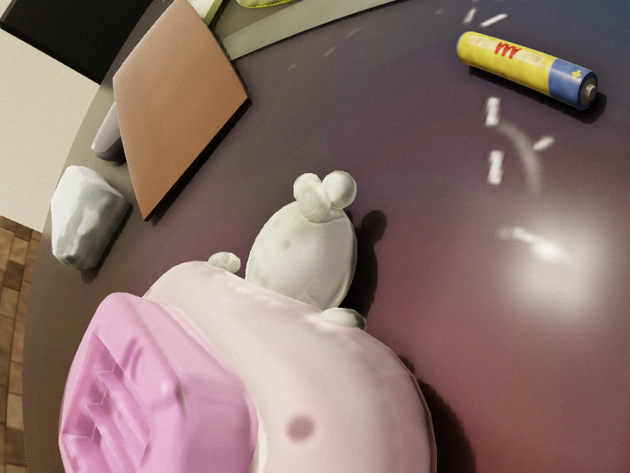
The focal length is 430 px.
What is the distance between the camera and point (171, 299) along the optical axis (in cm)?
11.9

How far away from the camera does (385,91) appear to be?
14.0cm

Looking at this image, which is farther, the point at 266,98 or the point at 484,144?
the point at 266,98

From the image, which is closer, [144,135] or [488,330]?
[488,330]

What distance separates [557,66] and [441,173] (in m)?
0.043

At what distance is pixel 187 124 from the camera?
8.71 inches

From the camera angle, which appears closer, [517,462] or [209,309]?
[517,462]

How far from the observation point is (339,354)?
0.077 metres

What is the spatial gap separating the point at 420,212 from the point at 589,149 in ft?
0.156

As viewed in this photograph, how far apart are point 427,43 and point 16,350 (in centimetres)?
91.0

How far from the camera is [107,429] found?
10.0 cm

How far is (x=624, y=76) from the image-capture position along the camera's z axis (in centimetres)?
8.3

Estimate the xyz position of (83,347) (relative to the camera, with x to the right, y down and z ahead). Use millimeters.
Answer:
(-70, 32, 112)

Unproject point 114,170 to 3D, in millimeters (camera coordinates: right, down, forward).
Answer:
(-169, -57, 331)

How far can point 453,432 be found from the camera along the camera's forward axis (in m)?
0.083

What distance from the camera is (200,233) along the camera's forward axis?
0.186m

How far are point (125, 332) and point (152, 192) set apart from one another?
143 mm
